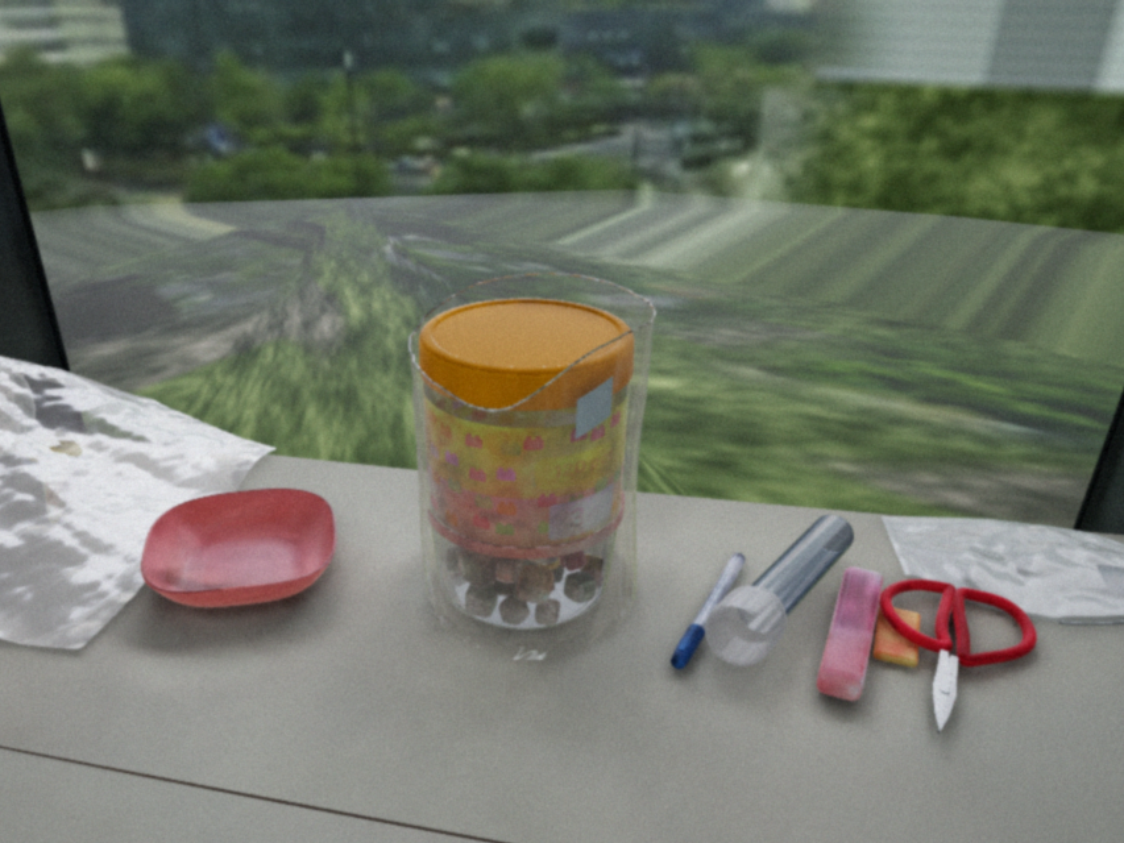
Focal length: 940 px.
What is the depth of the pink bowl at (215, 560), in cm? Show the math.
Real span ≈ 14.4 cm
Opposite edges: (141, 558), (337, 538)
Span in the image = sqrt((337 - 141)^2 + (558 - 538)^2) = 197 px
Distance = focal length * real span / span in the image = 940 * 14.4 / 197 = 68.7 cm
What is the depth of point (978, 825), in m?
0.516
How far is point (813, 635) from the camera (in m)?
0.660
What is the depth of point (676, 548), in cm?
75.7
